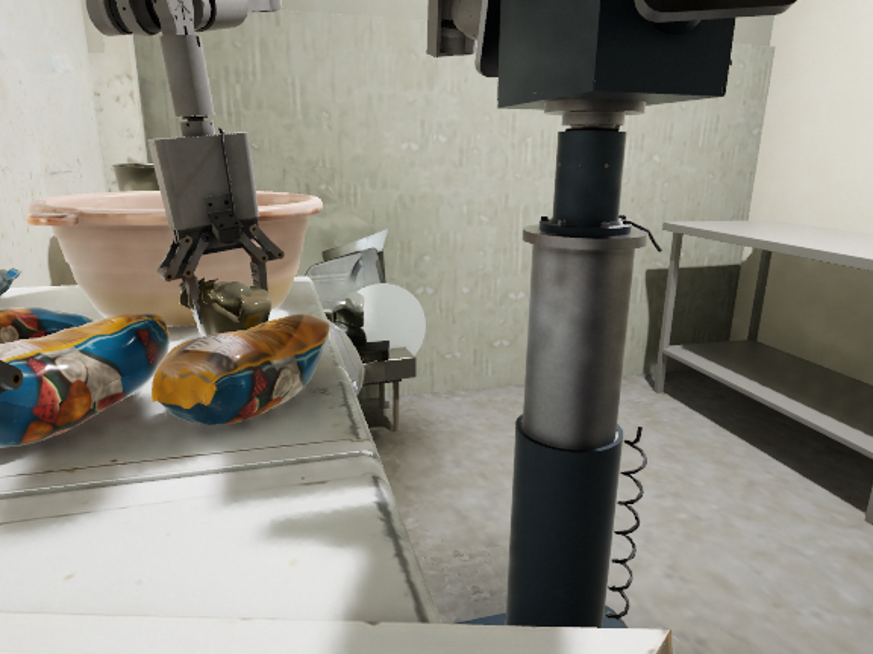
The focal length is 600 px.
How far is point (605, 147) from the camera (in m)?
0.728
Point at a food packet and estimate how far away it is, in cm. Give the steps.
Pixel: (232, 388)
Opposite edges: (151, 396), (322, 354)
Apparent size = √((322 − 151)² + (396 − 354)²) = 176 px
Real size ≈ 16.5 cm
Distance = focal length × real size / apparent size = 600 × 16.5 / 176 = 56.2 cm
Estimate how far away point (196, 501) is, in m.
0.427
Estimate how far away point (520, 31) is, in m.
0.765
